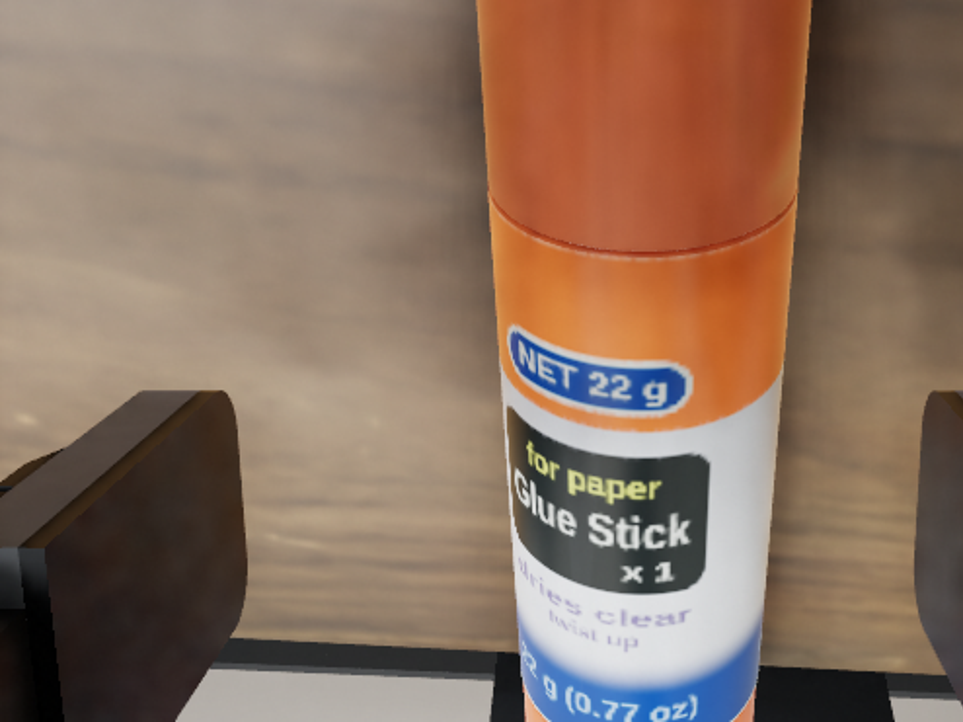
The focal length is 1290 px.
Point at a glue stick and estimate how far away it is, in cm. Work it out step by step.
Pixel: (661, 531)
Edges: (506, 451), (775, 458)
Size in pixels = sqrt((775 - 506)^2 + (458 - 451)^2) = 269 px
Actual size ≈ 2.6 cm
Distance = focal length * actual size / size in pixels = 1290 * 2.6 / 269 = 12.5 cm
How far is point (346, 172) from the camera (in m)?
0.13
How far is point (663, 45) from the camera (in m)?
0.09
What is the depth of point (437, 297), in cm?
13.8
